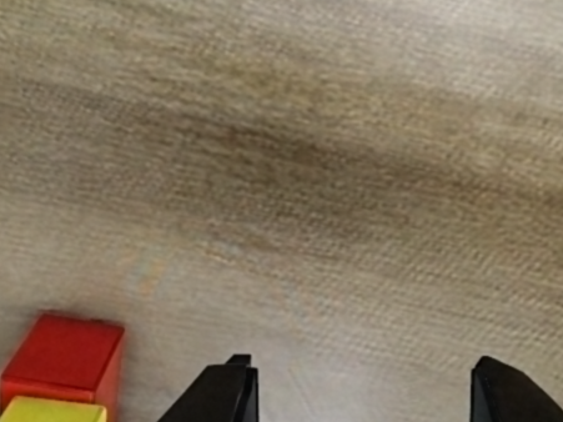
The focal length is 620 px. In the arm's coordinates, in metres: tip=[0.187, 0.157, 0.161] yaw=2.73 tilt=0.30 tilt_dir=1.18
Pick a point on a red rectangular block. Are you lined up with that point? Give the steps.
Red rectangular block: pixel (75, 373)
Going straight down, the gripper lands at: (358, 245)
Error right in the image ≈ -0.090 m
Error up in the image ≈ -0.032 m
Image right, in the arm's axes = (cos(yaw), sin(yaw)) = (cos(2.73), sin(2.73)) = (-0.916, 0.400)
Image up, in the arm's axes = (-sin(yaw), cos(yaw)) = (-0.400, -0.916)
Move = error right × image right + error up × image up = -0.090 × (-0.916, 0.400) + (-0.032) × (-0.400, -0.916) = (0.095, -0.007) m
New position = tip + move = (0.187, 0.157) + (0.095, -0.007) = (0.282, 0.150) m
Distance to move = √(0.095² + (-0.007)²) = 0.095 m
Lined up (within 0.02 m)? 0.095 ≥ 0.02, so no
